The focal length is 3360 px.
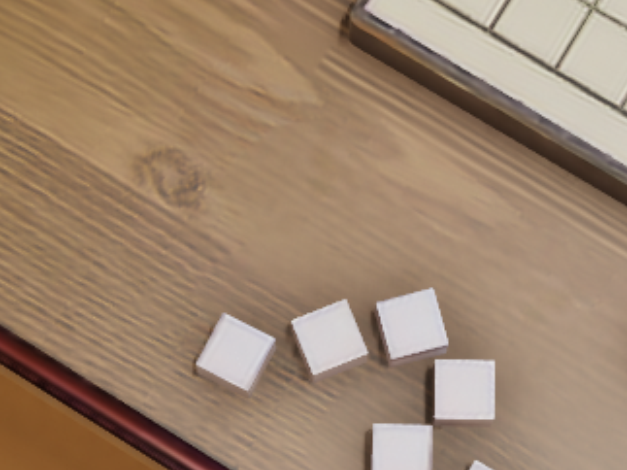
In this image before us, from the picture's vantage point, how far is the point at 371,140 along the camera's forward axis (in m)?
0.624

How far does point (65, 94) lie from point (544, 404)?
0.106 metres

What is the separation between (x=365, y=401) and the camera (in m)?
0.615

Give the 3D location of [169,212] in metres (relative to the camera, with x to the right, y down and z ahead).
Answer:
(-0.027, -0.004, 0.621)

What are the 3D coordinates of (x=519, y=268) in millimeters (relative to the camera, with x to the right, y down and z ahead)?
(38, 6, 619)

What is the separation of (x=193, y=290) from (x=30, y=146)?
4.1 centimetres

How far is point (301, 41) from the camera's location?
2.058 ft

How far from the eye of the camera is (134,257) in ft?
2.033

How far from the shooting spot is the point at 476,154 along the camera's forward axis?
0.623 m

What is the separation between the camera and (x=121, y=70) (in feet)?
2.054

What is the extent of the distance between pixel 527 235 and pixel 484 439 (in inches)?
1.52

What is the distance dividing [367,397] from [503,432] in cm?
2.6

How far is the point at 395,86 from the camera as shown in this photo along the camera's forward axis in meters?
0.626

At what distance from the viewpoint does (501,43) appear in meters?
0.611
